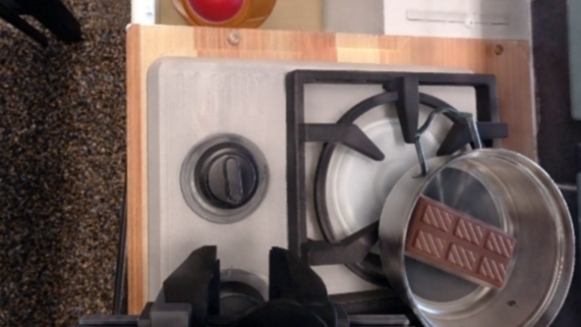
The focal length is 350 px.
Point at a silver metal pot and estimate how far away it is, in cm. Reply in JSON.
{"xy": [528, 283], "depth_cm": 18.9}
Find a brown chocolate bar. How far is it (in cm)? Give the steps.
Position in the image: (463, 242)
Endpoints: (448, 271), (470, 216)
Apparent span = √((470 - 448)² + (271 - 216)²) = 59 px
True span ≈ 3.2 cm
Depth = focal length × true span / apparent span = 350 × 3.2 / 59 = 19.0 cm
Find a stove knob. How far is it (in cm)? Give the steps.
Position in the image: (224, 168)
Endpoints: (227, 141), (227, 209)
Apparent span = 209 - 141 = 68 px
True span ≈ 3.5 cm
Depth = focal length × true span / apparent span = 350 × 3.5 / 68 = 18.0 cm
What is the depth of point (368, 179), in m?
0.20
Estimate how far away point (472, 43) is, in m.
0.24
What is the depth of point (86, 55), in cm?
69.4
